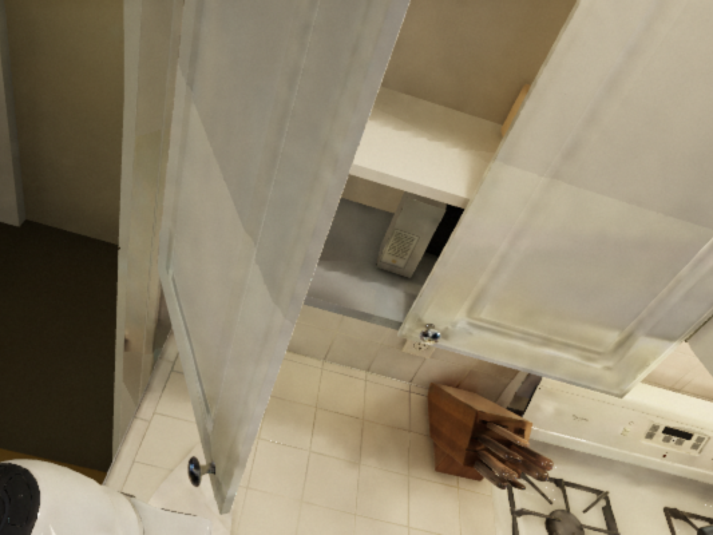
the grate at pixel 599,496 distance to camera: 136 cm
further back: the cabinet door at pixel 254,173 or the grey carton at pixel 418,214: the grey carton
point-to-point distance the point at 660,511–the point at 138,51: 150 cm
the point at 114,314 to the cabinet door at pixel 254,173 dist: 223 cm
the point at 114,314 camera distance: 243 cm
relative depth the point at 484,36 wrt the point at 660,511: -53 cm
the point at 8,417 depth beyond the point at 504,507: 70 cm
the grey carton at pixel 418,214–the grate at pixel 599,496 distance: 89 cm
